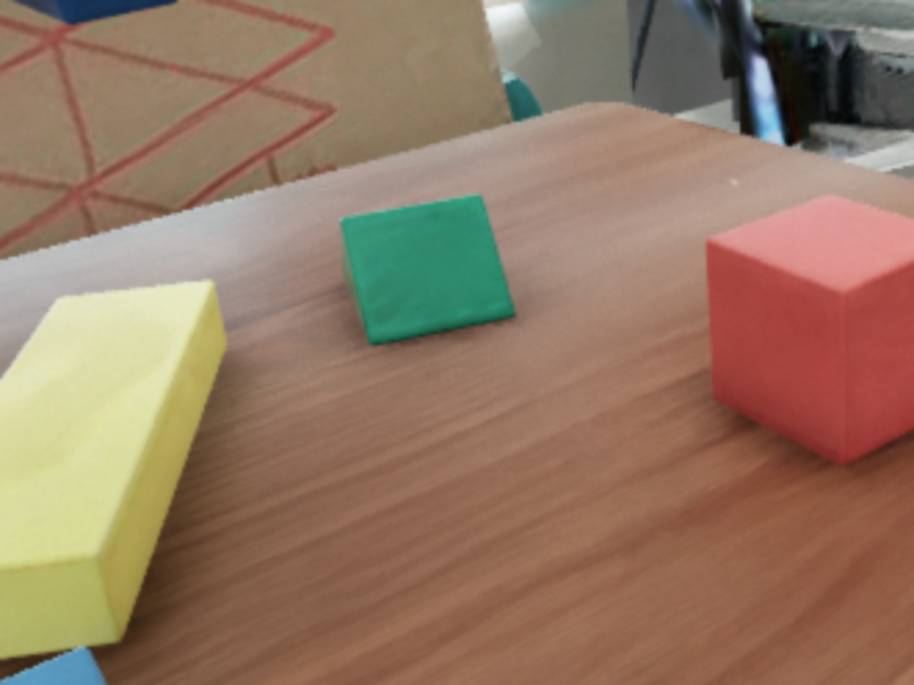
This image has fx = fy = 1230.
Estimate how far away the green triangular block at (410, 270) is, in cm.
24.4
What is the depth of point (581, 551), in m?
0.171
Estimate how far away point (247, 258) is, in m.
0.286
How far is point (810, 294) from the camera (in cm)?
17.8
